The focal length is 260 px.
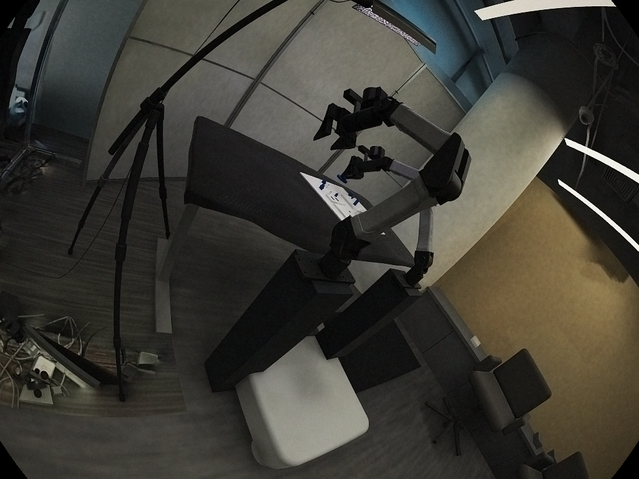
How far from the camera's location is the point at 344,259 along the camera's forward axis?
2.066 ft

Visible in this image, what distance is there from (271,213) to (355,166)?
640 mm

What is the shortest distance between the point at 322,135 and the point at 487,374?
1.981 m

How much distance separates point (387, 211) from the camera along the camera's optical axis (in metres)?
0.549

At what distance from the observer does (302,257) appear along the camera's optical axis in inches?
25.22

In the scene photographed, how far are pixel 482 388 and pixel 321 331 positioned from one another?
1225mm

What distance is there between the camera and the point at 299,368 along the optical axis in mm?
1012

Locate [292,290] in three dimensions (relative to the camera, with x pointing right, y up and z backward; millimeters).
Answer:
(-67, -130, -646)

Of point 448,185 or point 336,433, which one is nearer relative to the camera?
point 448,185

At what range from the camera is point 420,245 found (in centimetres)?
97.8

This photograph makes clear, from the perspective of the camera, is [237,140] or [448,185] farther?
[237,140]

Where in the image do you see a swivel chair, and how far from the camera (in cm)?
(500, 398), 132.7 cm

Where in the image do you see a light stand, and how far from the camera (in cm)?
[154, 116], 49.4 cm

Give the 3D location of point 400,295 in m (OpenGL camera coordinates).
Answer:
(0.316, -0.219, -0.960)

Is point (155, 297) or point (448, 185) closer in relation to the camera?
point (448, 185)

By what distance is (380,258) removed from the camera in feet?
3.468

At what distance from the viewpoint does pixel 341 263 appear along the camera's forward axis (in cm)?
62.4

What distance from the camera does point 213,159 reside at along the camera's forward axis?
29.01 inches

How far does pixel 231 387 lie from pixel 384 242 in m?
0.951
